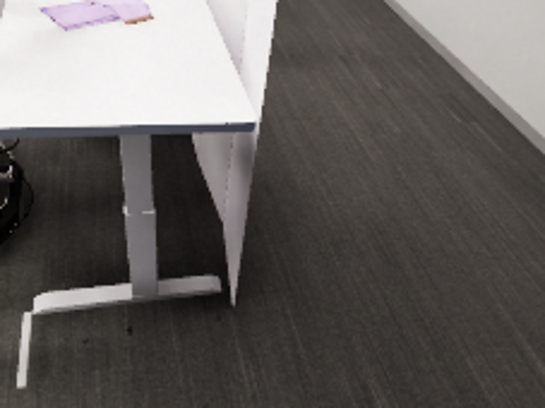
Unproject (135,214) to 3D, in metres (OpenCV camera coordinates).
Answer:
(-0.366, 0.036, 1.312)

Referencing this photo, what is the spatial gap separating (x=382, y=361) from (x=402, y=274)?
0.404m

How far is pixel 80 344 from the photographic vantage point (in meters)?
1.411

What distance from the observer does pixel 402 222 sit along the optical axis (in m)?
2.052

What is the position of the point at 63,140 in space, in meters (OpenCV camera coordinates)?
(-0.902, -0.263, 2.141)

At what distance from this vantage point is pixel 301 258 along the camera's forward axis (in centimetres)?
180.9

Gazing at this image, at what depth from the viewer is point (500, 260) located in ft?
6.423

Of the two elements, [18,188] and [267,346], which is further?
[18,188]

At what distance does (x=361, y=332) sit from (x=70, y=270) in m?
0.989

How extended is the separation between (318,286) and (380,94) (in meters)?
1.564

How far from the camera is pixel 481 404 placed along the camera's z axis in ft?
4.752

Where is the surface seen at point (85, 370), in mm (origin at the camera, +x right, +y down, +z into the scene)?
(-530, 480, 1350)

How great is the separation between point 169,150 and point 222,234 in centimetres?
56.5

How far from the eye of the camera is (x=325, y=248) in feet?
6.123

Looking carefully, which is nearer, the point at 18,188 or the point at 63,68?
the point at 63,68

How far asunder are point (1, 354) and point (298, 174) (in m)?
1.349

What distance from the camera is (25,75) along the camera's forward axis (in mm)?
1126

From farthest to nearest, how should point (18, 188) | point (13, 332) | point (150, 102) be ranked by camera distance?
point (18, 188)
point (13, 332)
point (150, 102)

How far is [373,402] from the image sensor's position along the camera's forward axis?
140.3 centimetres

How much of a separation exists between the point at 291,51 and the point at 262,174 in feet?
4.267

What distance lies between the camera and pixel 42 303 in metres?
1.468

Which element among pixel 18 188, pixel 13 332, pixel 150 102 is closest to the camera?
pixel 150 102
